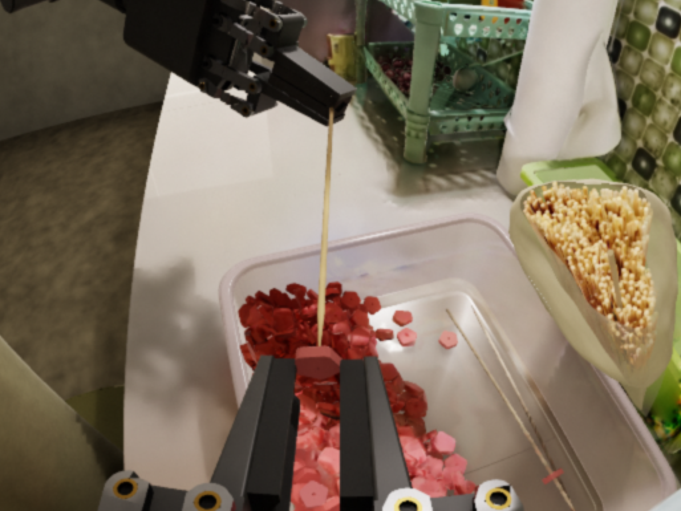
- Please compute the straight-line distance between the white paper towel roll at (539, 124) and the red hexagonal chunk at (328, 363). Use a full sentence.
- The distance from the white paper towel roll at (539, 124) to the red hexagonal chunk at (328, 363) is 38.7 cm.
- Please compute the straight-line distance between pixel (607, 307) and the wooden stick at (324, 279). Use a full sentence.
- The distance from pixel (607, 307) to the wooden stick at (324, 279) is 13.0 cm.
- Please compute the straight-line distance between pixel (120, 183) and the mint green rack at (428, 13). Use a full sentence.
- The distance from pixel (120, 183) to the mint green rack at (428, 13) is 176.4 cm.
- Please compute the straight-line distance between pixel (93, 254) and pixel (96, 201). Tell me briefly.
- The distance from pixel (93, 254) to pixel (96, 201) is 35.2 cm.
